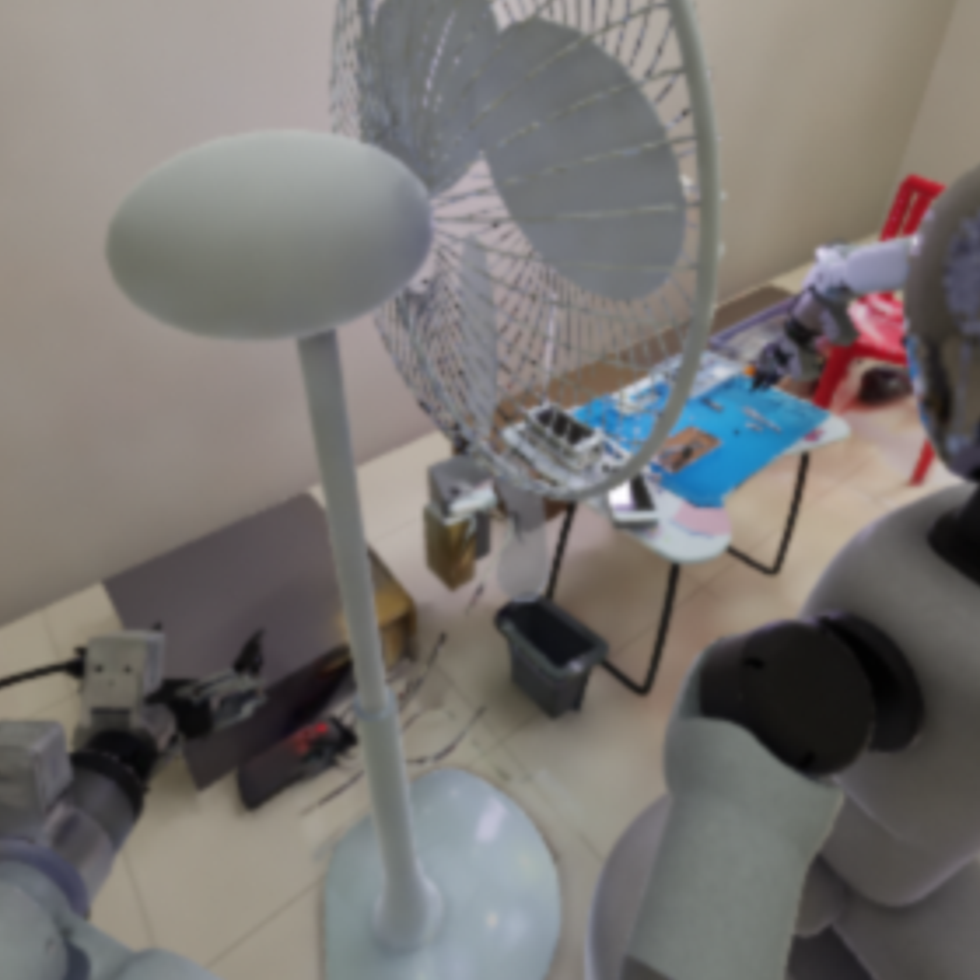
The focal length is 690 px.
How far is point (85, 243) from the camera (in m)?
1.27
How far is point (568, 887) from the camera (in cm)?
109.0
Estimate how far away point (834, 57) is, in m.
2.60
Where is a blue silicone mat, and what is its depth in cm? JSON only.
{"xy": [736, 453], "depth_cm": 130.8}
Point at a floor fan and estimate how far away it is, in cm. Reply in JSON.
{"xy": [470, 852], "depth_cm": 107.9}
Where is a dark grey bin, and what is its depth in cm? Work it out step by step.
Position in the image: (558, 649)
Edge pixels: (502, 605), (584, 687)
Apparent size = sqrt((584 - 502)**2 + (687 - 605)**2) = 116 px
Actual size ~ 21.1 cm
Distance from the camera = focal length * actual size / apparent size = 690 * 21.1 / 116 = 125.5 cm
